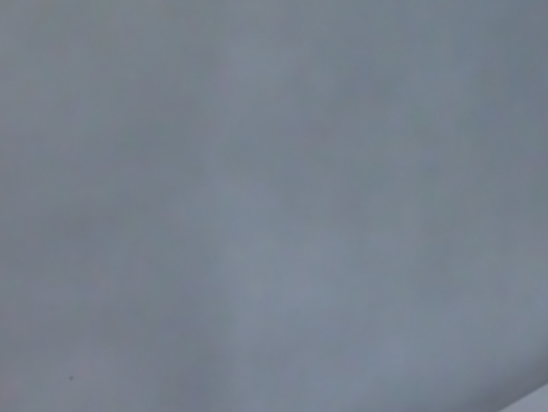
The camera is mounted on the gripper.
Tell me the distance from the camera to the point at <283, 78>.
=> 17.9 inches
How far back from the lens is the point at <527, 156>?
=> 25.2 inches
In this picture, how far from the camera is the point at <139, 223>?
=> 16.0 inches
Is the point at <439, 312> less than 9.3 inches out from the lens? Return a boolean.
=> false
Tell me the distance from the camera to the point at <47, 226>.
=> 14.8 inches
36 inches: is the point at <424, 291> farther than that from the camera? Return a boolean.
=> false
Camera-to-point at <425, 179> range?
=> 21.8 inches
